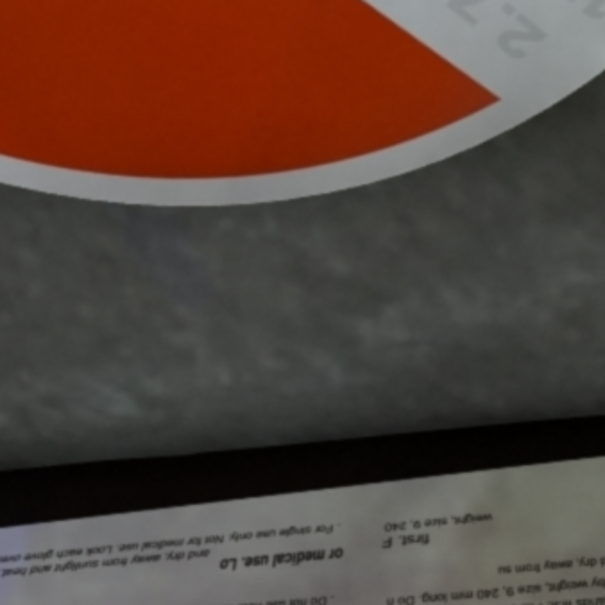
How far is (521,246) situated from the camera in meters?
0.154

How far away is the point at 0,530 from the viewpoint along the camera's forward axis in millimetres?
180

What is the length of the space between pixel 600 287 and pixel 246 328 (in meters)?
0.046

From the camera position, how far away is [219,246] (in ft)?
0.523

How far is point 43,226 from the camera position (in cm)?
16.1

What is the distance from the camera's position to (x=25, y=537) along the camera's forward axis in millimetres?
178

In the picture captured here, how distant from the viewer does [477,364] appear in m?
0.170

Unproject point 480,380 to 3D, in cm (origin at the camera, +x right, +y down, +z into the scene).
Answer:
(2.5, 1.1, 17.2)

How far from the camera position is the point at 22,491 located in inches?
7.30

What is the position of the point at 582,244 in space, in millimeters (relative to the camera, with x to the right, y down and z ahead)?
(35, -7, 153)

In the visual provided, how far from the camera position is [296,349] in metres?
0.167

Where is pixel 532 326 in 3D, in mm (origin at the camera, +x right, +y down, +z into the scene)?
(31, 3, 164)

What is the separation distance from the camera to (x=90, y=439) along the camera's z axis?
0.185 metres

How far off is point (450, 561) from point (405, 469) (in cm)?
1.8
